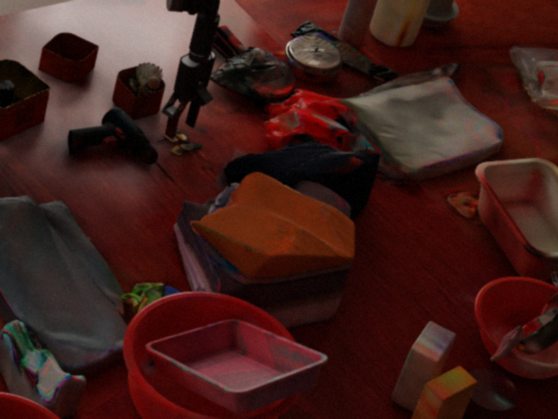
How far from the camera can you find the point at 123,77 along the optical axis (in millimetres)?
3959

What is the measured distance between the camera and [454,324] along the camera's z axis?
12.046ft

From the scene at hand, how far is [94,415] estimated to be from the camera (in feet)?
10.66

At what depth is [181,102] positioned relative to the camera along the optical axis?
3795mm

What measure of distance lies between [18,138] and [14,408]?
84.0 cm

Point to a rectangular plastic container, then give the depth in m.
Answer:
(554, 218), 3.971 m

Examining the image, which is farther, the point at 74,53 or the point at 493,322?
the point at 74,53

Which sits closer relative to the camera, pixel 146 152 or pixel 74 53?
pixel 146 152

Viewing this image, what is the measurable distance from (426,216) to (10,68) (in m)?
0.96

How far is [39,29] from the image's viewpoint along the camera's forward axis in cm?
409.9

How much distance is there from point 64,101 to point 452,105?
0.92 metres

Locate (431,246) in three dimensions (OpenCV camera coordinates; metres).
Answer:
(0.327, 0.080, 3.843)

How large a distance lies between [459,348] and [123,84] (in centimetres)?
93.9

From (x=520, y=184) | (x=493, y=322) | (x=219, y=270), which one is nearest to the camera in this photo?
(x=219, y=270)

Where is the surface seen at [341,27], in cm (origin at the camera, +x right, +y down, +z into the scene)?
(15.1, -44.1, 434.2)

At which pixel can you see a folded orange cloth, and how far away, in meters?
[261, 220], 3.473 meters

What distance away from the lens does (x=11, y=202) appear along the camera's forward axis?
3.55 meters

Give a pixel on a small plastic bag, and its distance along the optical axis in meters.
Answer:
(553, 70), 4.377 meters

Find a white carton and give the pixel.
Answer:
[441,341]

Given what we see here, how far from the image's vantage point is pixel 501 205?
383.4 cm

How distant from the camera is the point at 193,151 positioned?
389.6cm
